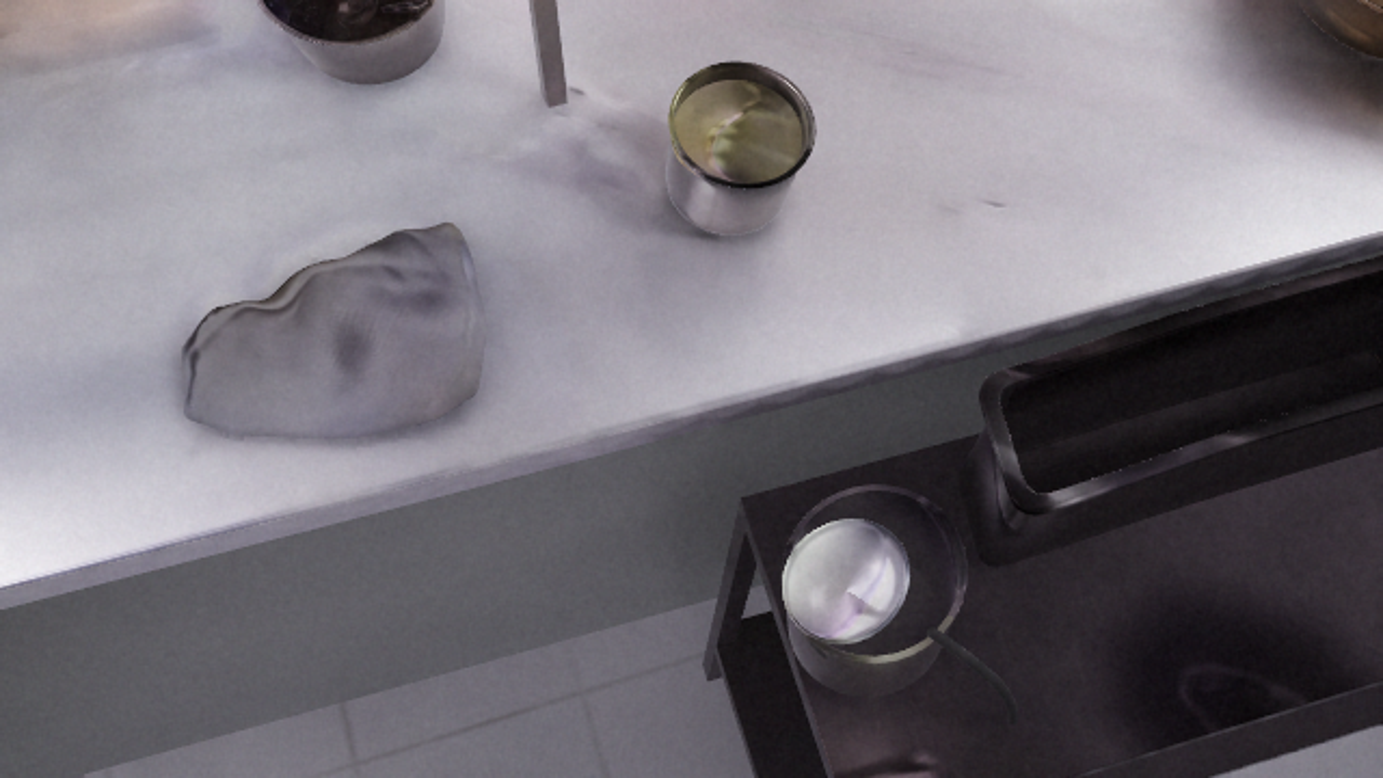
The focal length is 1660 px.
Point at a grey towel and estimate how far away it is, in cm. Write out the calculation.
Location: (394, 305)
Opposite edges: (186, 378), (483, 310)
Size in the image = sqrt((483 - 186)^2 + (378 - 310)^2) = 305 px
Physical size: about 25.9 cm
Depth = focal length * physical size / size in the image = 1660 * 25.9 / 305 = 141.0 cm
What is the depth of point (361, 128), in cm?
153.9
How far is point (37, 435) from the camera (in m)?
1.400
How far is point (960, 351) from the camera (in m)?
1.495
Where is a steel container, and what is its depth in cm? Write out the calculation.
Location: (724, 217)
Opposite edges: (692, 224), (770, 69)
Size in the image = sqrt((770 - 692)^2 + (224 - 69)^2) = 174 px
Physical size: about 15.3 cm
Depth = focal length * physical size / size in the image = 1660 * 15.3 / 174 = 146.0 cm
